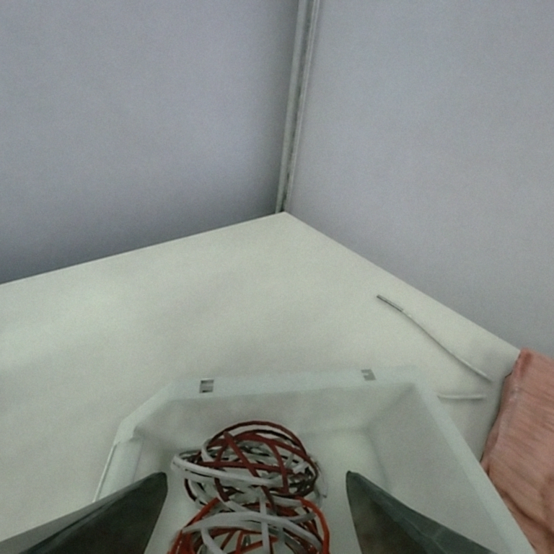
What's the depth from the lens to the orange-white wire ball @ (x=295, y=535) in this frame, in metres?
The orange-white wire ball @ (x=295, y=535) is at a depth of 0.110 m.
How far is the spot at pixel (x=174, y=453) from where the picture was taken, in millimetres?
The spot at pixel (x=174, y=453) is at a depth of 151 mm.
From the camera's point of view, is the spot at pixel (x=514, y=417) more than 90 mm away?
Yes.
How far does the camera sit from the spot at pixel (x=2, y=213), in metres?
Relative to the camera, the spot at pixel (x=2, y=213) sits at a depth of 0.246 m.
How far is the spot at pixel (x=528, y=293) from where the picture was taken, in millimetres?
In this image, the depth of the spot at pixel (x=528, y=293) is roughly 267 mm.
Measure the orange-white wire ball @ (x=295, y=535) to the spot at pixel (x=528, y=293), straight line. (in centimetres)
Measured in 3D, the distance from the orange-white wire ball @ (x=295, y=535) to the spot at pixel (x=528, y=293) is 34.4 cm.
